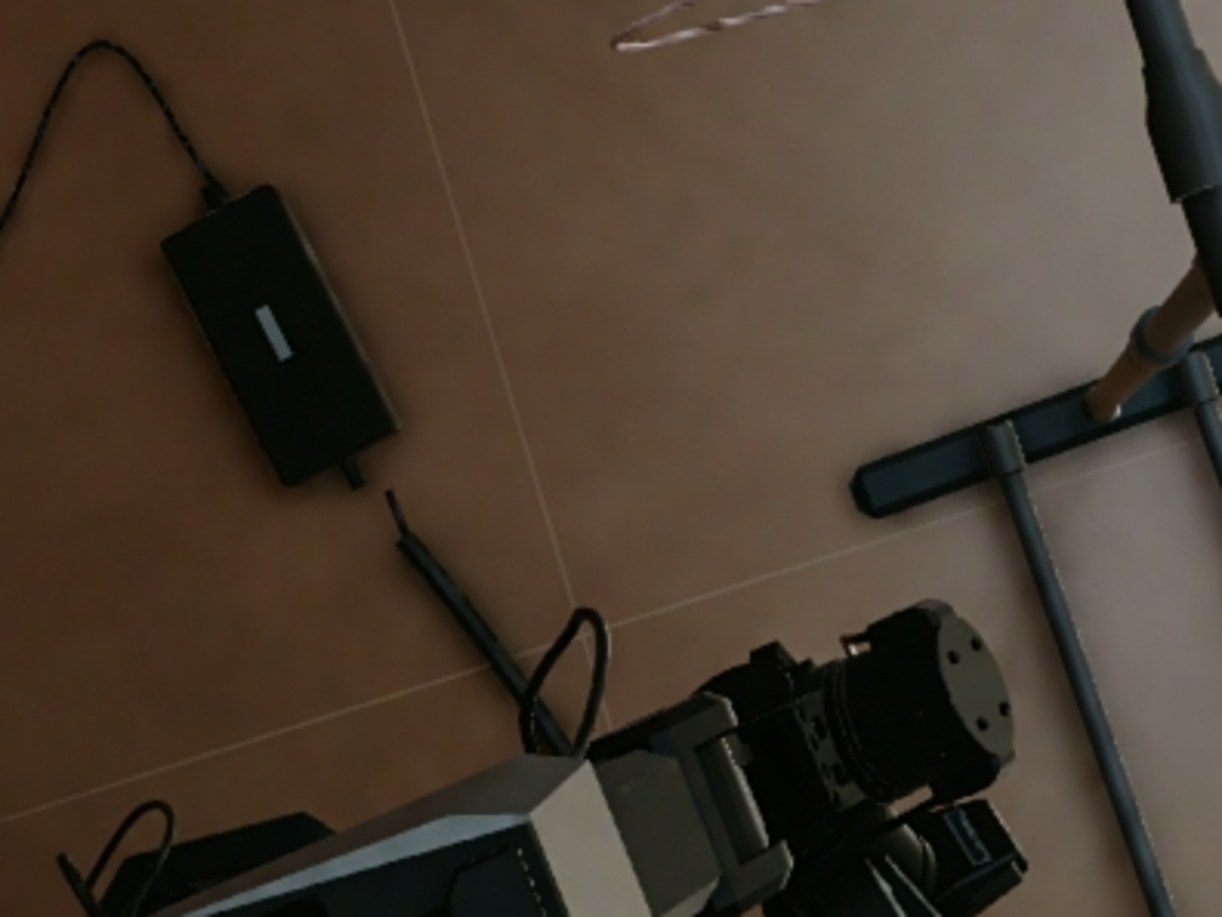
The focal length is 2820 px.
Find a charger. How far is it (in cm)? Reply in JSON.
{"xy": [319, 415], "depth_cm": 208.6}
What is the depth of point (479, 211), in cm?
212.5
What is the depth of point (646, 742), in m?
0.96
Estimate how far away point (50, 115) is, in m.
2.15
